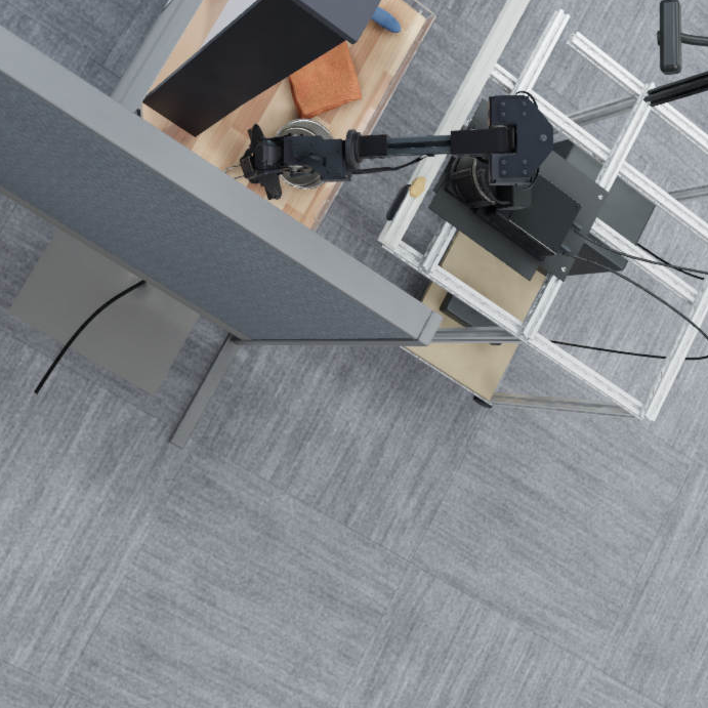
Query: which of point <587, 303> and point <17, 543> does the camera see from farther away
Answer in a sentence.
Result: Of point <587, 303> and point <17, 543>, the more distant from the viewpoint is point <587, 303>.
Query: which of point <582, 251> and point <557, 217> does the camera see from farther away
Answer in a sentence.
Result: Of point <582, 251> and point <557, 217>, the more distant from the viewpoint is point <582, 251>.
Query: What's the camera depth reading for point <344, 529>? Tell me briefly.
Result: Point <344, 529> appears at a camera distance of 2.37 meters.
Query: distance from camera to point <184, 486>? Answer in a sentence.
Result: The distance between the camera and point <184, 486> comes out to 2.24 meters.
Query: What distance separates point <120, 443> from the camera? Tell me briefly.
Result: The z-distance from the camera to point <120, 443> is 2.20 meters.
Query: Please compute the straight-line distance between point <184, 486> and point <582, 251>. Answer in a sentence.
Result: Point <582, 251> lies at a distance from point <184, 486> of about 0.85 meters.
